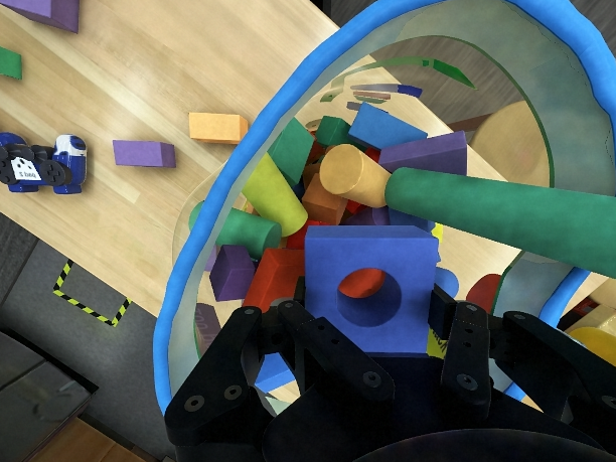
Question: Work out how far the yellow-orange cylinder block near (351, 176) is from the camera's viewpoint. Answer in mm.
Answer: 174

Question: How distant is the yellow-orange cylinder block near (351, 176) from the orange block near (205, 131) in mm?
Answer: 273

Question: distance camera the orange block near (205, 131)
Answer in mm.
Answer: 349

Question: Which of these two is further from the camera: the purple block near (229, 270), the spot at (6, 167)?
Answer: spot at (6, 167)

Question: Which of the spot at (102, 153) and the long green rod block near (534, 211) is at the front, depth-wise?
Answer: long green rod block near (534, 211)

